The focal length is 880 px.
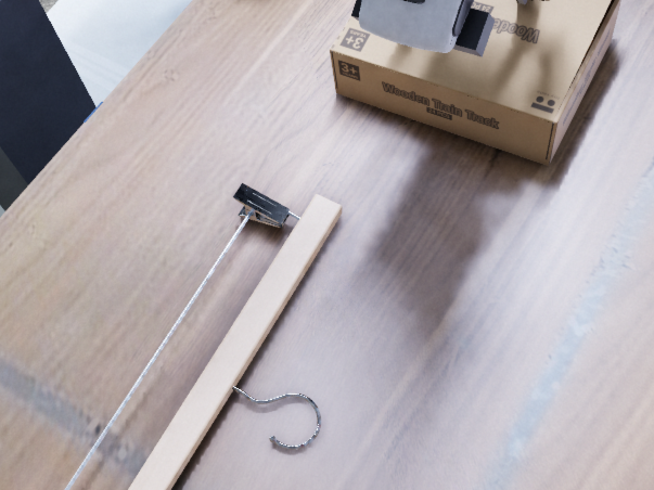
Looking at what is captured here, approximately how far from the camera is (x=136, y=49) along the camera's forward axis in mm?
1521

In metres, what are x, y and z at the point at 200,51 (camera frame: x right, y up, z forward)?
(-0.123, 0.188, 0.850)

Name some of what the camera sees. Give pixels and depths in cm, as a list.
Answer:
- wooden bar [259, 306]: 69.1 cm

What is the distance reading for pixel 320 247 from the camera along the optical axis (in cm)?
72.6

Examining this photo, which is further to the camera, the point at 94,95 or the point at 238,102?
the point at 94,95

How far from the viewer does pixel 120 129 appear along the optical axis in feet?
2.672

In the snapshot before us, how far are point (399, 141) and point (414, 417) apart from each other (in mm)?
248

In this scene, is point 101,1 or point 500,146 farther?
point 101,1

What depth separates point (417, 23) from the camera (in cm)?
56.7

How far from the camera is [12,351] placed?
714 millimetres

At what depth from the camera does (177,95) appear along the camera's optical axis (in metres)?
0.826

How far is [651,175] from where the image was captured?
2.400 feet

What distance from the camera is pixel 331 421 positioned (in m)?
0.659

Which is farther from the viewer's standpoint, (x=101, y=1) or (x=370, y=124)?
(x=101, y=1)

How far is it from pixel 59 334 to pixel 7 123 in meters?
0.390

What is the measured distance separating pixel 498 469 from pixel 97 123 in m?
0.475

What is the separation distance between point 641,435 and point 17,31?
0.750 meters

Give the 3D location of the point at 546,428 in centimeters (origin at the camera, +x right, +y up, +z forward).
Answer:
(15.5, -13.1, 64.1)
